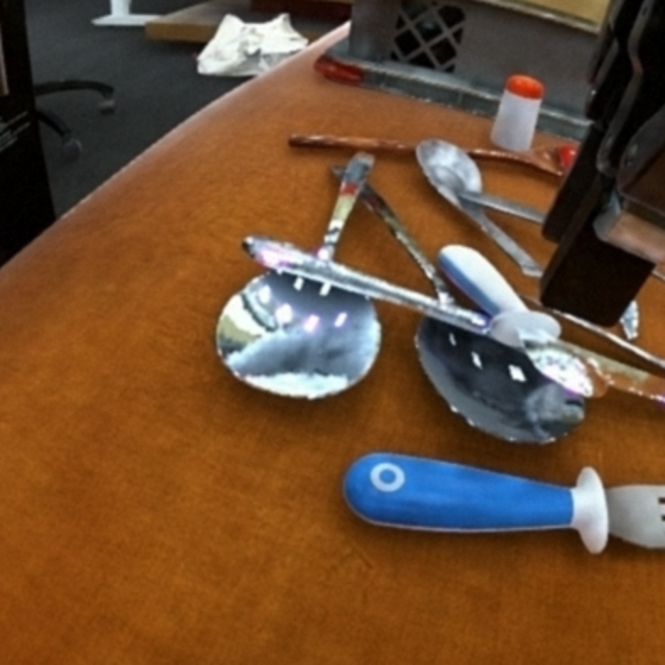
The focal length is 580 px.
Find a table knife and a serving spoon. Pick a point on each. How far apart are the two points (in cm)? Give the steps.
Table knife: at (271, 247), depth: about 24.5 cm
Serving spoon: at (325, 334), depth: about 23.5 cm
Gap across the image: about 4.4 cm
Depth gap = 24.5 - 23.5 = 1.0 cm
Straight-line distance = sqrt(gap across the image^2 + depth gap^2) = sqrt(4.4^2 + 1.0^2) = 4.5 cm
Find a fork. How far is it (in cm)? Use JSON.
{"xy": [483, 500], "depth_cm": 16.9}
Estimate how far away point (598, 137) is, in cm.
14.6
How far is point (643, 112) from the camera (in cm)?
10.5
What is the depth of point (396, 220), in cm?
29.7
